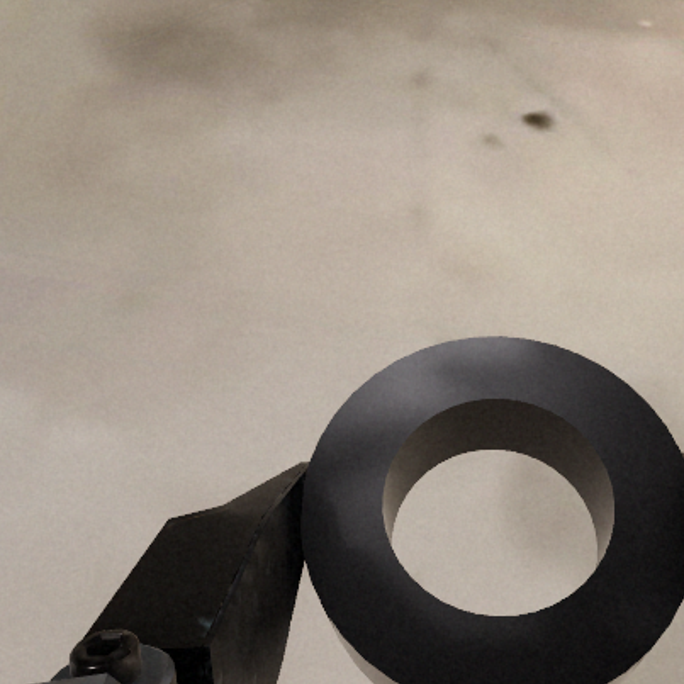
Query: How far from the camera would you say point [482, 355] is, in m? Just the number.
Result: 0.130
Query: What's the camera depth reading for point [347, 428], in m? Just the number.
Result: 0.126
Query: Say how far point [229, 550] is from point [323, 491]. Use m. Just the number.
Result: 0.032
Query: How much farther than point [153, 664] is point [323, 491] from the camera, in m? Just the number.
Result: 0.051
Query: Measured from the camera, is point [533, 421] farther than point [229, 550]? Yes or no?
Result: Yes.
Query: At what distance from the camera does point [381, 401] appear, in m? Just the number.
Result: 0.128
